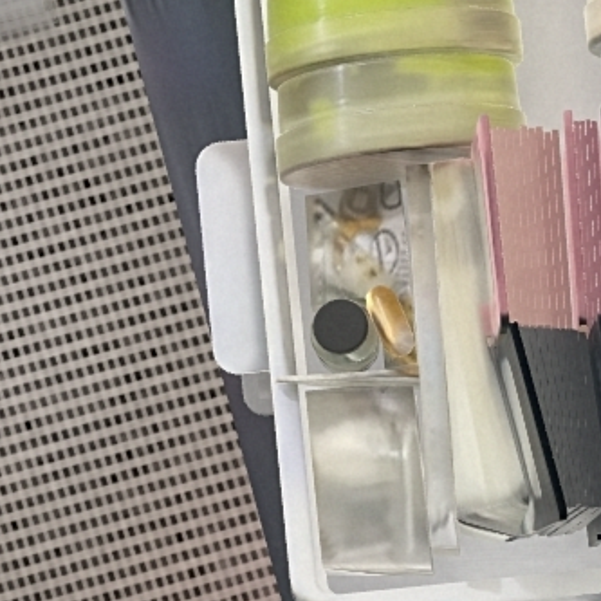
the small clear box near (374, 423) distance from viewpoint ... 1.2 m
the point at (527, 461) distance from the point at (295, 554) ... 0.1 m
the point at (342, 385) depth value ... 1.3 m
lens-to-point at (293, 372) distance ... 1.3 m
